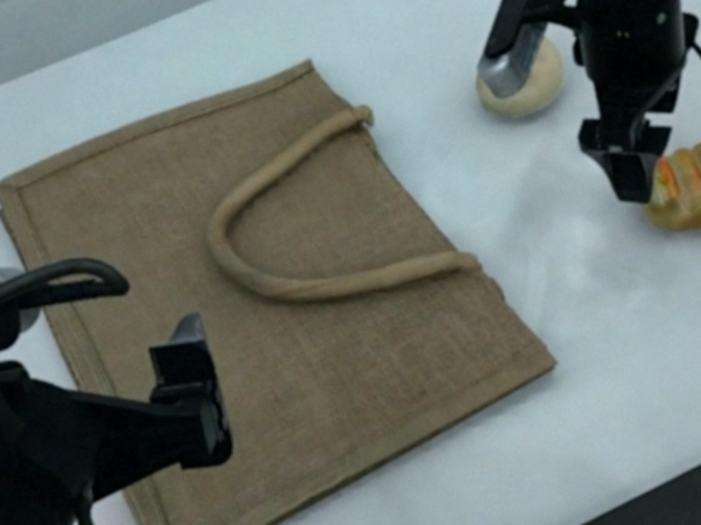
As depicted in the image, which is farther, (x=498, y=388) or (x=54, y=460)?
(x=498, y=388)

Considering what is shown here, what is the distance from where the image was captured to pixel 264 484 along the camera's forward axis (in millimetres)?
797

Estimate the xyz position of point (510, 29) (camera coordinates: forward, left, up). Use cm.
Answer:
(74.9, -9.8, 14.3)

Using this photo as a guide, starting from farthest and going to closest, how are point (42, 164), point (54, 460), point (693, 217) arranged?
1. point (42, 164)
2. point (693, 217)
3. point (54, 460)

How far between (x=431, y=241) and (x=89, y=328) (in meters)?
0.262

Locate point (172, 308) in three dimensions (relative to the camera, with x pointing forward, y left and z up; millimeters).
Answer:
(904, 131, -34)

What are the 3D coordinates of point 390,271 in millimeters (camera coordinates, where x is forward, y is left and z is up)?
(862, -28, -6)

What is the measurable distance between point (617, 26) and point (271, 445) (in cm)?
34.6

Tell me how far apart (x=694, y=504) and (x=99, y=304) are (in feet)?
1.536

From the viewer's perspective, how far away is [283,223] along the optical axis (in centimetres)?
93.3

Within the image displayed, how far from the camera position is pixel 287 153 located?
956 mm

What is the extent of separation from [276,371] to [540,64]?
1.052 ft

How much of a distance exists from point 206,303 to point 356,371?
135 mm

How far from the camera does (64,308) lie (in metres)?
0.933

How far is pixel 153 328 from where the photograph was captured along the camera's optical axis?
2.942 feet

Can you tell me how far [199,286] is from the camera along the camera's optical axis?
91.3 cm

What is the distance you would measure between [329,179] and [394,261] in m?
0.102

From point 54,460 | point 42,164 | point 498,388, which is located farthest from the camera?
point 42,164

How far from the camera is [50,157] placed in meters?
1.008

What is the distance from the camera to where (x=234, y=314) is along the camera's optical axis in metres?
0.888

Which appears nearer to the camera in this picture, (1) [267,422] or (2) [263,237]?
(1) [267,422]

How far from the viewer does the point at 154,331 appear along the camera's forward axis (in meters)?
0.895
